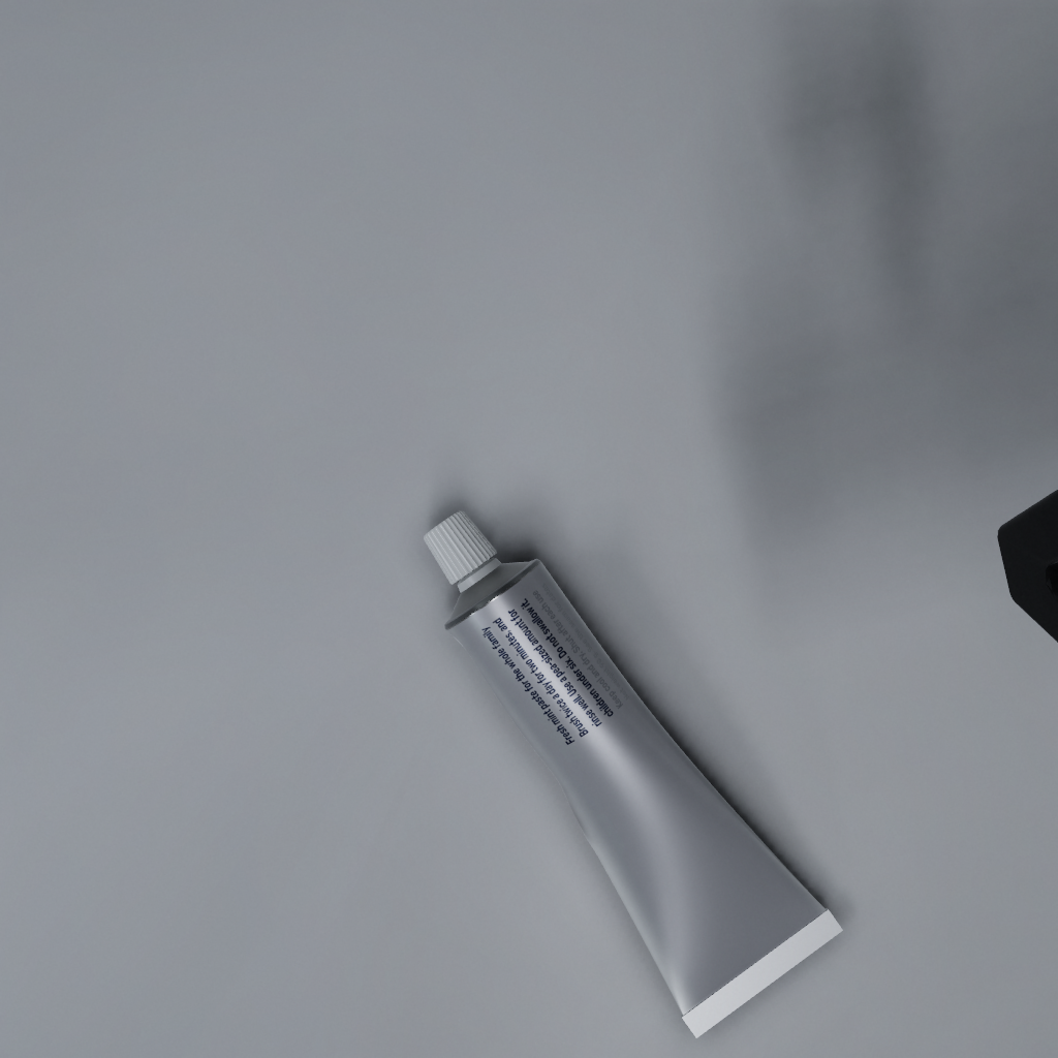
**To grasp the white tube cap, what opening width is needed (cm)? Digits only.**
1.5

